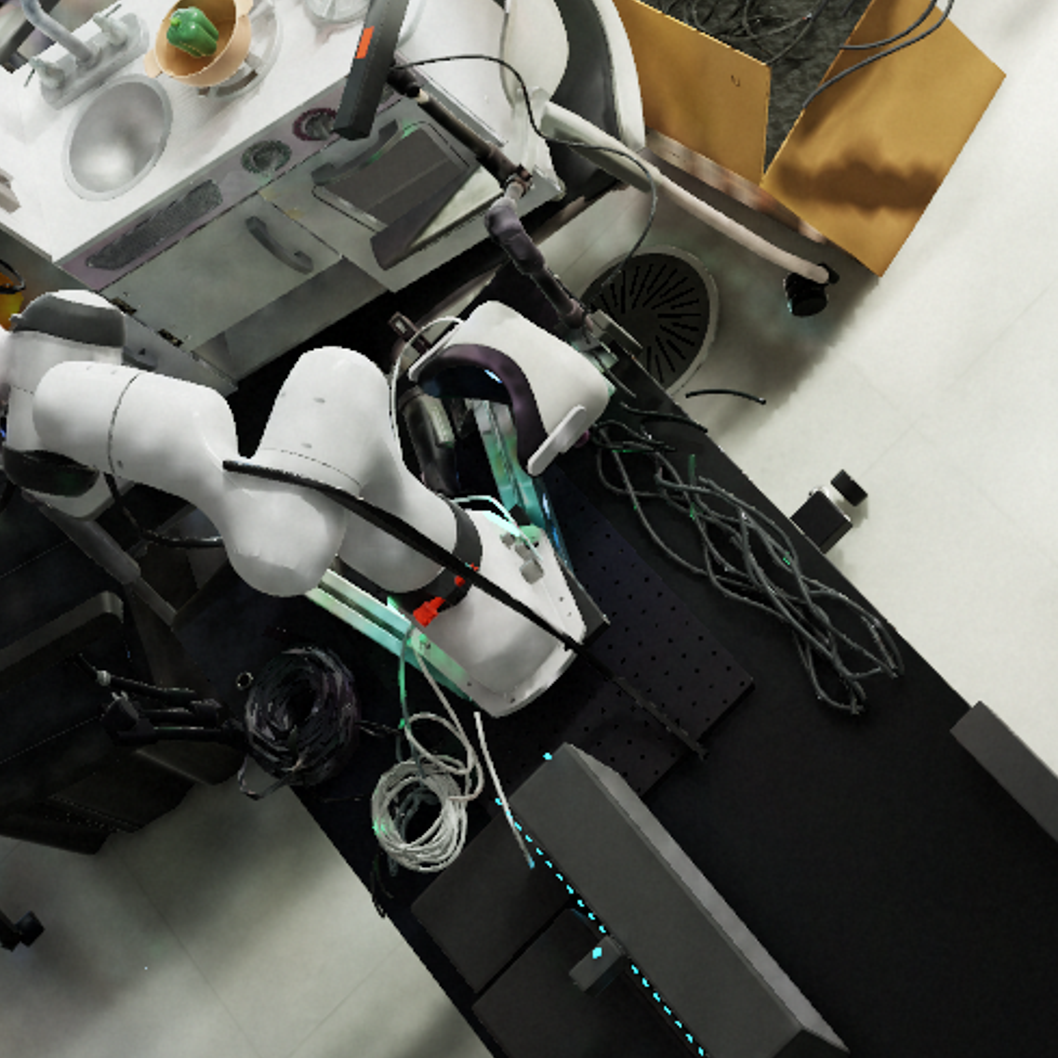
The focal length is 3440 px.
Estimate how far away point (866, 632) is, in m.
3.477
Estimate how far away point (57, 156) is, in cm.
414.3
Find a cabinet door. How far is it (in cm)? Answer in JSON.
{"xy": [204, 275], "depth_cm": 418.2}
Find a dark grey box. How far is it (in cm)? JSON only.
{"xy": [587, 836], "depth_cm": 342.6}
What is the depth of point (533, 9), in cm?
414.9
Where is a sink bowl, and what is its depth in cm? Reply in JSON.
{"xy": [126, 150], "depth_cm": 416.5}
